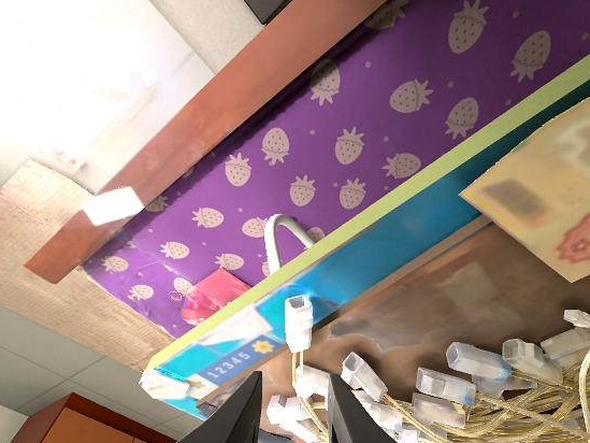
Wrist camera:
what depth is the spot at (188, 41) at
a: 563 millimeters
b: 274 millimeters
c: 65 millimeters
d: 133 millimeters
a
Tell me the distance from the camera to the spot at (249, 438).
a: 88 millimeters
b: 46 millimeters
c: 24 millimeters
a
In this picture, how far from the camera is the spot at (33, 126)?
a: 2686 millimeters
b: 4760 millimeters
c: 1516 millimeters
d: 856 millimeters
d
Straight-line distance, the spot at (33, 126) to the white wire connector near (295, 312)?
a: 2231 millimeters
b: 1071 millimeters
b
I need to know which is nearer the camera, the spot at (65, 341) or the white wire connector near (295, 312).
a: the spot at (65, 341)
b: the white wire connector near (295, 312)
b
